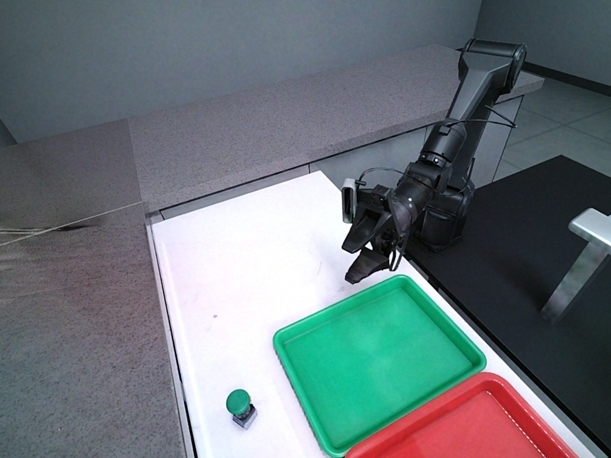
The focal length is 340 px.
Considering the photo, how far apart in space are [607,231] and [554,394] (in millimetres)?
291

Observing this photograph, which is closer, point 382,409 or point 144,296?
point 382,409

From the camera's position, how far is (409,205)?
510 millimetres

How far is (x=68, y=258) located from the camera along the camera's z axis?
76.6 centimetres

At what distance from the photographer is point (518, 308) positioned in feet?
2.305

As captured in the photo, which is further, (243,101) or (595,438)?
(243,101)

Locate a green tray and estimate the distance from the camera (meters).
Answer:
(352, 349), 0.659 meters

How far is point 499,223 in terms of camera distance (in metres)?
0.889

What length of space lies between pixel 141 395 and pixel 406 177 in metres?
0.547

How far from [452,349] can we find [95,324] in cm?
67.2

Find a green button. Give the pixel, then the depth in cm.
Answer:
(241, 399), 53.2 cm

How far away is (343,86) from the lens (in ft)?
4.582

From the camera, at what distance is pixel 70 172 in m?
1.045

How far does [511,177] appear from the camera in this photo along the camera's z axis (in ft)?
3.388

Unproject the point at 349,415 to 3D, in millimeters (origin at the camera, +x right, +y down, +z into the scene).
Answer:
(75, 315, 573)

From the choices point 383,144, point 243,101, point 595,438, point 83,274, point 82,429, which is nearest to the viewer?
point 82,429

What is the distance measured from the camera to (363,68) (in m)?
1.530

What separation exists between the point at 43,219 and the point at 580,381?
122.6 cm

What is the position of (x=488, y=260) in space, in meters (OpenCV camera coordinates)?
(0.432, 0.075, 0.800)
